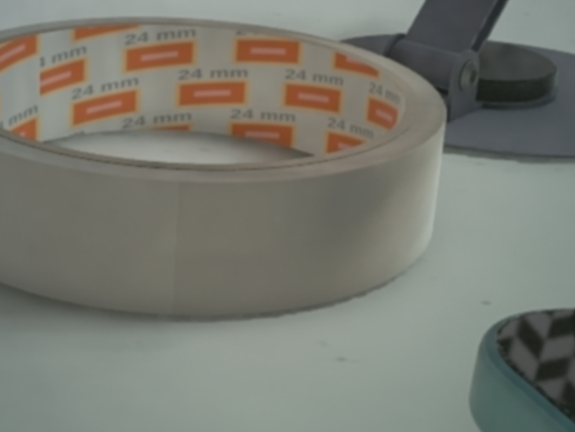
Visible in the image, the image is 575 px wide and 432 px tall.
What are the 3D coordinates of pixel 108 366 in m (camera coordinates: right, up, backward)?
(-0.025, -0.021, -0.194)

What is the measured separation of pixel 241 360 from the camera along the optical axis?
0.198 m

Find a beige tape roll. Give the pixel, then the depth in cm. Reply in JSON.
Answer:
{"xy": [82, 217], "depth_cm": 20.3}

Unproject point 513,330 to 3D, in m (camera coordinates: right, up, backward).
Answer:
(0.022, -0.011, -0.137)

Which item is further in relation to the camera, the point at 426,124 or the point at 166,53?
the point at 166,53

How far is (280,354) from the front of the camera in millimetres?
201

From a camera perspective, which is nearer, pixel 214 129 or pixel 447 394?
pixel 447 394

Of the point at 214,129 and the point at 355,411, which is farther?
the point at 214,129

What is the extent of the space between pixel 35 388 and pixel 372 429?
0.147ft

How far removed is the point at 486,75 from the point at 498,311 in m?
0.100

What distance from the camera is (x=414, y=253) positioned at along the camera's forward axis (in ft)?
0.756

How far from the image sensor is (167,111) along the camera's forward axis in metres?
0.282

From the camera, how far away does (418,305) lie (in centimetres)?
21.9

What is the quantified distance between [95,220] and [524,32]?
20.3cm

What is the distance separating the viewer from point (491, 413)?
13.0cm

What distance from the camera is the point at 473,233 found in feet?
0.811

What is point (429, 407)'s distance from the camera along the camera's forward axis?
19.0cm
